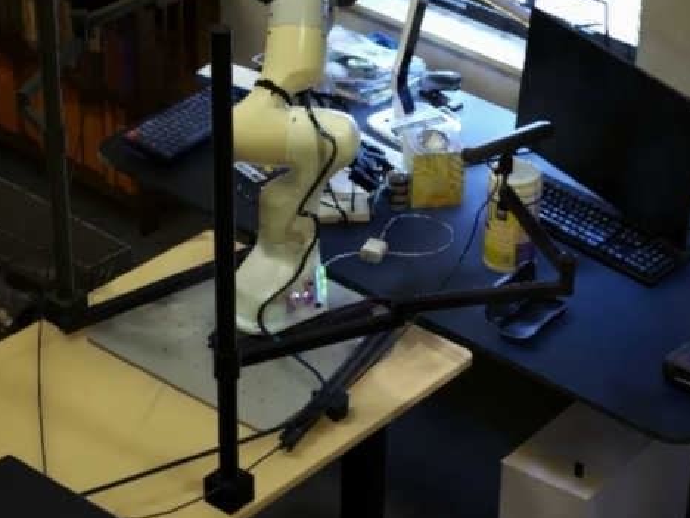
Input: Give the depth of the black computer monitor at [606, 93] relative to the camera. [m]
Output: 4.09 m
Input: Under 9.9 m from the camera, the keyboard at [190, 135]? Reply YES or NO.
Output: YES
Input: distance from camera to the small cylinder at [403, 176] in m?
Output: 4.27 m
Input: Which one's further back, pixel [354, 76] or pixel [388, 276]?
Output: pixel [354, 76]
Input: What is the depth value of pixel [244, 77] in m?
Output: 4.78 m
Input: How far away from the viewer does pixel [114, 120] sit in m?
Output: 5.57 m
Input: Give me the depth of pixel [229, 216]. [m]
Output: 3.11 m
